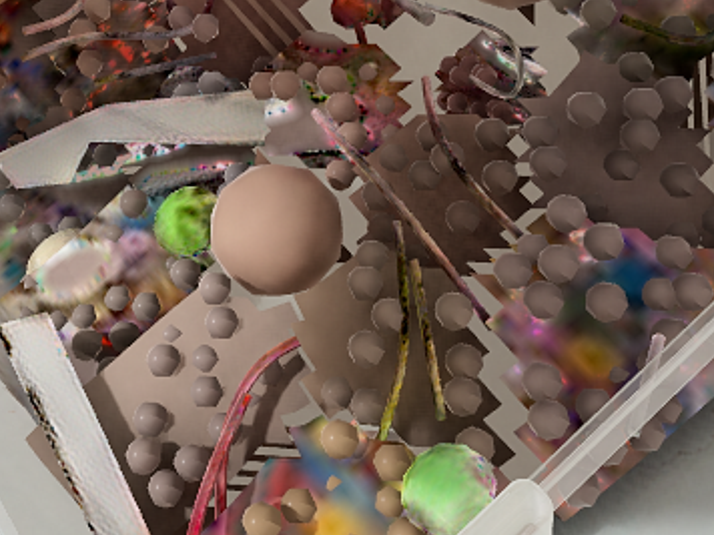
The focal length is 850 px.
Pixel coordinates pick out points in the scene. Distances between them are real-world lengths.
(1) For the log: distance between pixel (145, 407) and pixel (63, 149)? Answer in a sentence.
Solution: It's about 2.1 inches.
(2) Give me the depth of pixel (586, 199). Tell me briefly.
Solution: Maybe 5.4 inches.
(3) i need the depth for pixel (123, 321)
Tell me briefly.
Solution: 6.0 inches or so.
(4) Report the depth value at pixel (63, 149). Tell me briefly.
Solution: Estimated at 6.2 inches.
